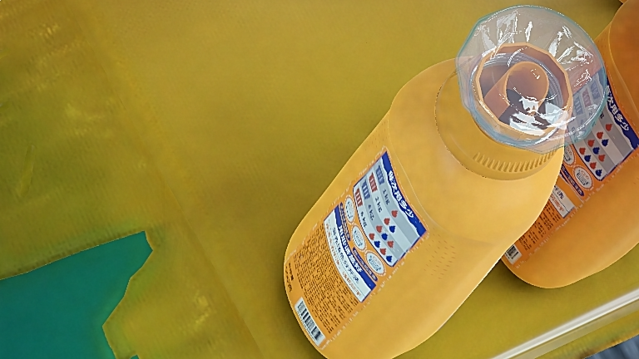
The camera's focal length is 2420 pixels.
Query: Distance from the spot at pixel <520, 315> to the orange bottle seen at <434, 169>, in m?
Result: About 0.26 m
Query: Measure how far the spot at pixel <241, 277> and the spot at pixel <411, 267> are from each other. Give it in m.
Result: About 0.16 m
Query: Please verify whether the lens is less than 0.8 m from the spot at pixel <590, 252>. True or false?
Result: False
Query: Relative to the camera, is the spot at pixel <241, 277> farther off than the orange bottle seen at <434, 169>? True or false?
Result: True
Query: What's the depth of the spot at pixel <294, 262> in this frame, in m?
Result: About 1.22 m
